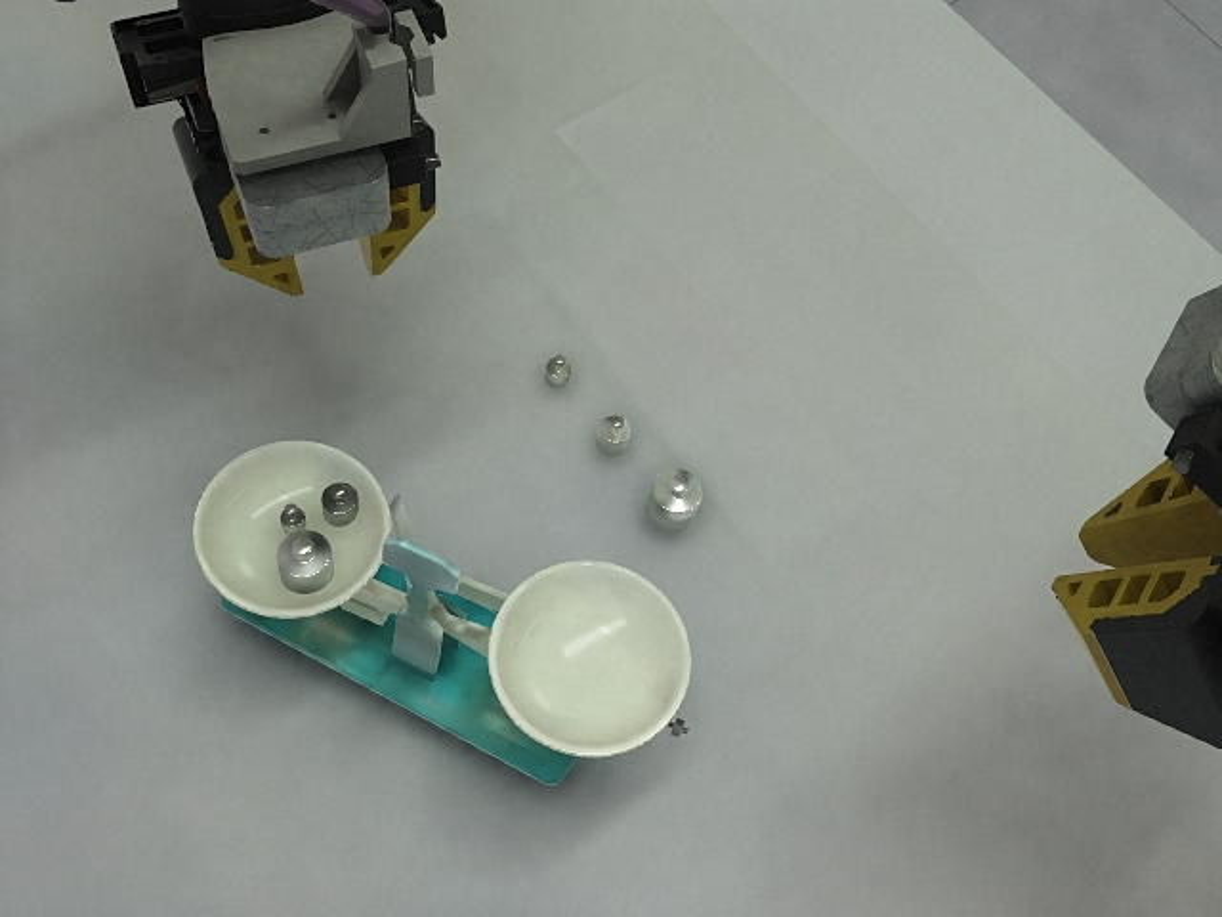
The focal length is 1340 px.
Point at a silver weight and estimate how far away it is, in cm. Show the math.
Location: (682, 495)
Endpoints: (659, 530), (686, 470)
Span in pixels = √((686 - 659)² + (530 - 470)²) = 66 px
Actual span ≈ 3.0 cm
Depth = focal length × actual span / span in pixels = 1340 × 3.0 / 66 = 60.9 cm
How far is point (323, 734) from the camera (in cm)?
54.3
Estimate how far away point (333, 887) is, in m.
0.52
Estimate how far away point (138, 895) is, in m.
0.51
